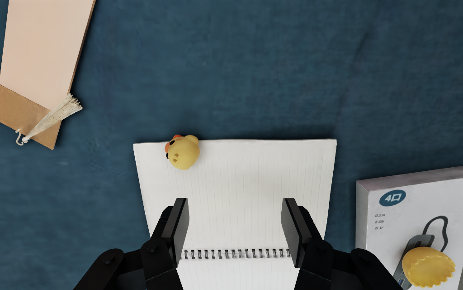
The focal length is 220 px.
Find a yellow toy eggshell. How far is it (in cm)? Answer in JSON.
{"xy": [415, 261], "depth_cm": 22.5}
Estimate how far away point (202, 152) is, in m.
0.229
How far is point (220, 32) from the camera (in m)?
0.194
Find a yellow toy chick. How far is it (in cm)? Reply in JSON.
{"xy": [183, 158], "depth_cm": 20.0}
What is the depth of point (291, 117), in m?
0.219
